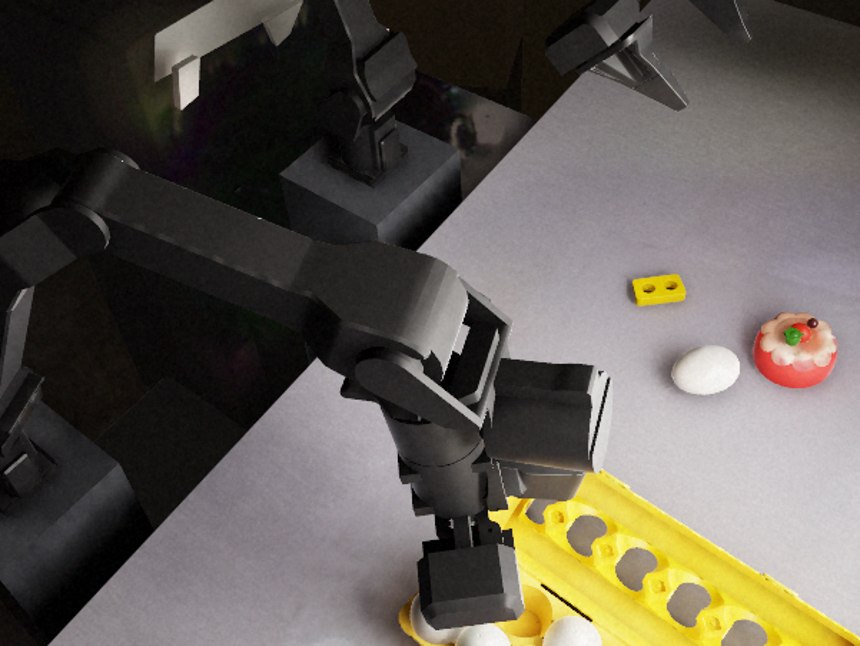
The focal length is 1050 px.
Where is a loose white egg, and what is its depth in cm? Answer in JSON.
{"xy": [703, 368], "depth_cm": 87.3}
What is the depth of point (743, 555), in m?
0.806
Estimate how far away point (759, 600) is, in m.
0.744
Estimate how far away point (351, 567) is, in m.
0.846
